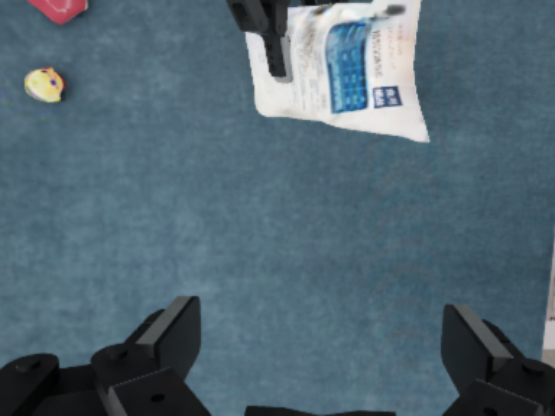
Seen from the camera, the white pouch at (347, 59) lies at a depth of 309 mm.
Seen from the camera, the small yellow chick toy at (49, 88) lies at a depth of 464 mm.
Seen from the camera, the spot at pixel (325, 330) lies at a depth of 508 mm.
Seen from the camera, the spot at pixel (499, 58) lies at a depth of 436 mm.
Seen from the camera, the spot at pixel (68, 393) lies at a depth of 98 mm.
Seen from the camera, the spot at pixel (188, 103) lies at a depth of 479 mm.
